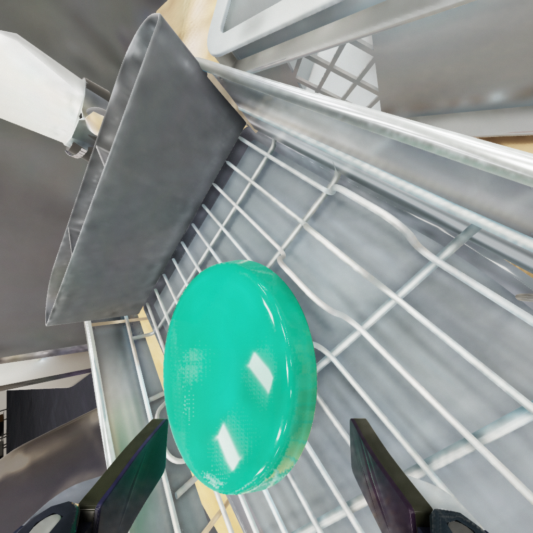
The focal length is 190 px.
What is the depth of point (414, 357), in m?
0.135
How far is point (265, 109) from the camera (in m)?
0.145
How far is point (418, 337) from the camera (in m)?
0.135
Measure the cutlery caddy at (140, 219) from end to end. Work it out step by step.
True size ≈ 29.2 cm
Endpoints: (108, 317), (195, 58)
Apparent size = √((195 - 108)² + (317 - 58)²) = 273 px
